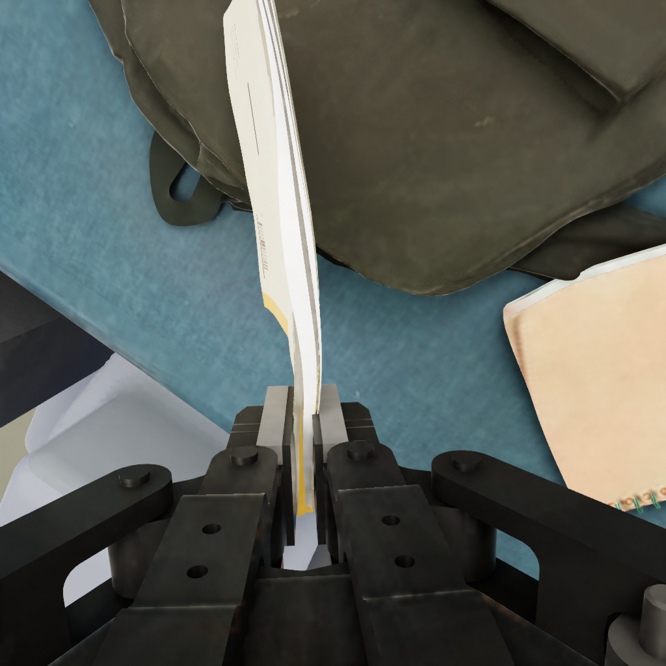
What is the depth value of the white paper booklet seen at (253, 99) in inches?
Measured from the camera, the white paper booklet seen at (253, 99) is 10.4 inches away.
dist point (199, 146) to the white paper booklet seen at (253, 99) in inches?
The estimated distance from the white paper booklet seen at (253, 99) to point (199, 146) is 3.8 inches.
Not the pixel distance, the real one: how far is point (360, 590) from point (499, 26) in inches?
Point (360, 590) and point (499, 26) sit about 12.5 inches from each other.
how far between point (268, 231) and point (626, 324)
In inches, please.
The straight-line distance between point (268, 231) and point (626, 324) is 8.1 inches.
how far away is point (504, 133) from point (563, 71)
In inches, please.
A straight line from point (563, 71) to point (504, 133) would be 1.6 inches long.
